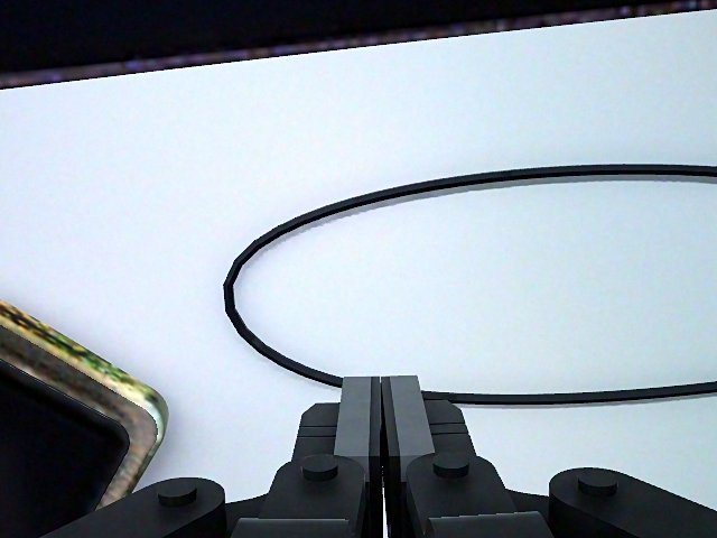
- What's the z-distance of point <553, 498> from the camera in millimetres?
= 107
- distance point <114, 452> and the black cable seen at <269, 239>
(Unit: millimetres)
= 80
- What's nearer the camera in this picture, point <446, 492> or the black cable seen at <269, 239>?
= point <446, 492>
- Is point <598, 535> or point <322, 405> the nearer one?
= point <598, 535>
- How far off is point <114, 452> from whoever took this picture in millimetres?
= 259
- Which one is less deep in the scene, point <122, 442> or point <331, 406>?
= point <331, 406>
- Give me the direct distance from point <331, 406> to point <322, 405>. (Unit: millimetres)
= 2
